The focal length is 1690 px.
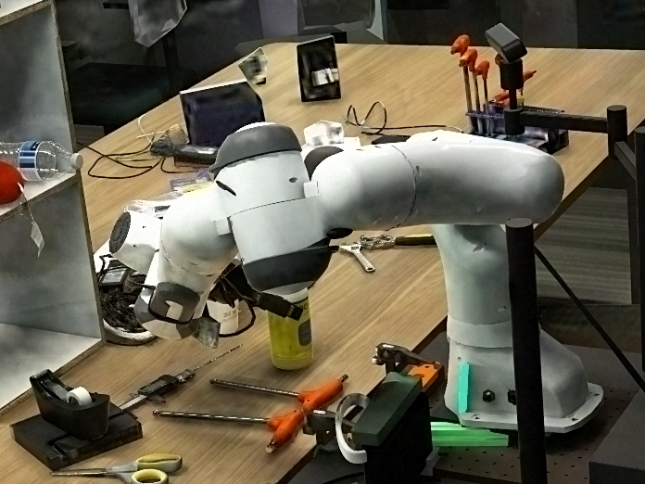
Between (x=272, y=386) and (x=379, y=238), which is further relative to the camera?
(x=379, y=238)

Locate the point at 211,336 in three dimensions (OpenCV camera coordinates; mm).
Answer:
(-168, 143, 2565)

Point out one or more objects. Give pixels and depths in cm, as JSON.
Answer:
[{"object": "black tape dispenser", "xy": [62, 411], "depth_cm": 252.1}, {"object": "red oval toy", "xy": [6, 187], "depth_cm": 263.6}]

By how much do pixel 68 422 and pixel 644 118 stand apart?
177.4cm

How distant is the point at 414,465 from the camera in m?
2.265

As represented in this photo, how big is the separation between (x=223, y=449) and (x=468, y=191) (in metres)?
0.590

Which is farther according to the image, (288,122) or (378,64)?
(378,64)

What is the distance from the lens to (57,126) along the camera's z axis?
276.2cm

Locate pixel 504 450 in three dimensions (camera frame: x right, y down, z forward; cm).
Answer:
(25.0, 28.6, 233.8)

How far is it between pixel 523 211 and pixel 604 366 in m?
0.462

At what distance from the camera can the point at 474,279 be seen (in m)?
2.305

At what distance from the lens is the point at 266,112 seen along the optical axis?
4.133m

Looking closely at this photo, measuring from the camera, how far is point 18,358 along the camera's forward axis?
284.3 centimetres

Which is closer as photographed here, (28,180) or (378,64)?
(28,180)

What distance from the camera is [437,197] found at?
2164mm

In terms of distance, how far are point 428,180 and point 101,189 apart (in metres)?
1.669

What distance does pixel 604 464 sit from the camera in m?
2.124

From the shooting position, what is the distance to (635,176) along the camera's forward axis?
2.489 meters
